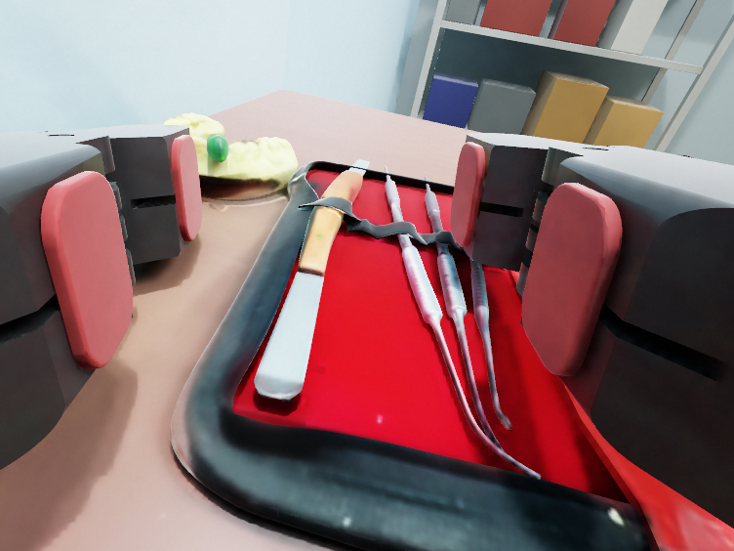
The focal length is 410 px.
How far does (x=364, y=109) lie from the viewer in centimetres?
41.4

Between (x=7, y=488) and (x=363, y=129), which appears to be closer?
(x=7, y=488)

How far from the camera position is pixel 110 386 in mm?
99

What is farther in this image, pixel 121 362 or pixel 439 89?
pixel 439 89

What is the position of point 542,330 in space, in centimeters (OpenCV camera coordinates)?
(3.5, 1.1, 8.7)

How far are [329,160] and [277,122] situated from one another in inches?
3.33

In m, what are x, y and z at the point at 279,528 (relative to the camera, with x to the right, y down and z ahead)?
(-0.018, 0.051, 0.082)

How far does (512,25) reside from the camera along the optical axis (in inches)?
67.76

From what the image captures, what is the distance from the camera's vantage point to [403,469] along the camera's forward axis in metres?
0.087

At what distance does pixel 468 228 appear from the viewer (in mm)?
140

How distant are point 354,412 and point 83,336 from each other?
2.52 inches

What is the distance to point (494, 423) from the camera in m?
0.111

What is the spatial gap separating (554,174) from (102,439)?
0.125m

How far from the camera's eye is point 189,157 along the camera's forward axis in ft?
0.445

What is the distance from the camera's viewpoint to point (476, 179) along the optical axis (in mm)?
133

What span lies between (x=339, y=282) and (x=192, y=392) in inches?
2.68

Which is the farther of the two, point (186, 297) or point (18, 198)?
point (186, 297)
